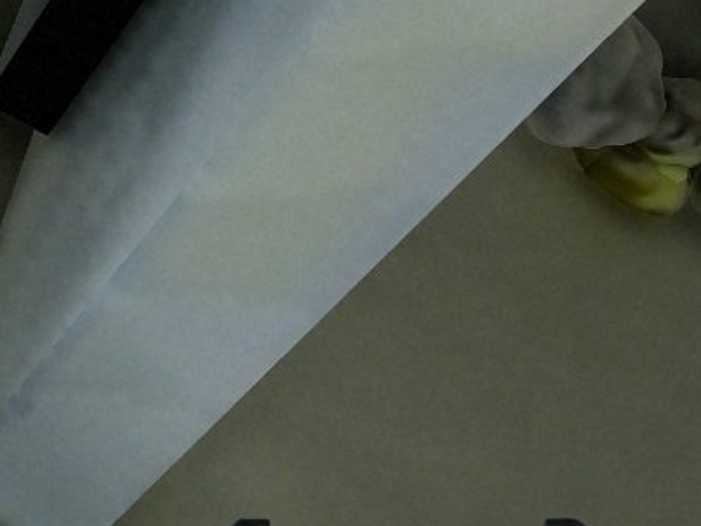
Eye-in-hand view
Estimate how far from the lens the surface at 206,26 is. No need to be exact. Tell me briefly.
17cm.
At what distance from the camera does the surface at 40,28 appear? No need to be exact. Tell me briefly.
About 22cm.
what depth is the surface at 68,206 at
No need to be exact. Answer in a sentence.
That's 19cm.
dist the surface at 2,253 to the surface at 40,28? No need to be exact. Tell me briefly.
approx 3cm
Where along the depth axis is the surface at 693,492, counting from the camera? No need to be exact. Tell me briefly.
Close to 29cm.
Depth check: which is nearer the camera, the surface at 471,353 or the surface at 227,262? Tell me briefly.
The surface at 227,262, it seems.
